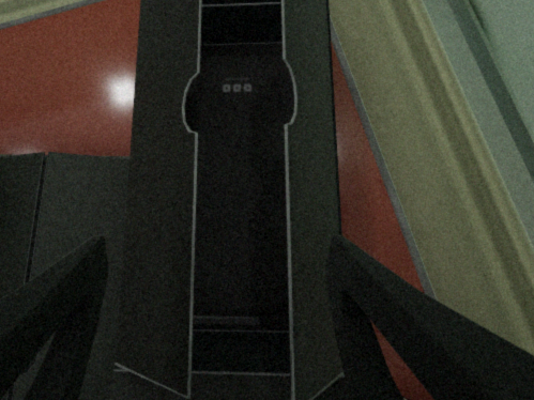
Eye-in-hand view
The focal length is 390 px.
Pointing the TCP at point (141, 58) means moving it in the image up.
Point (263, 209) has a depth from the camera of 8.6 inches.
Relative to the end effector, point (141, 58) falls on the left.
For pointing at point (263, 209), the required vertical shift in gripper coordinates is down.
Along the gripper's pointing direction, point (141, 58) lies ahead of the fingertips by 3.9 inches.
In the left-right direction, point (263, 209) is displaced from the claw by 0.9 inches right.
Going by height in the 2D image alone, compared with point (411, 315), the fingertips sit higher.
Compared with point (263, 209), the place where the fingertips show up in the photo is lower.
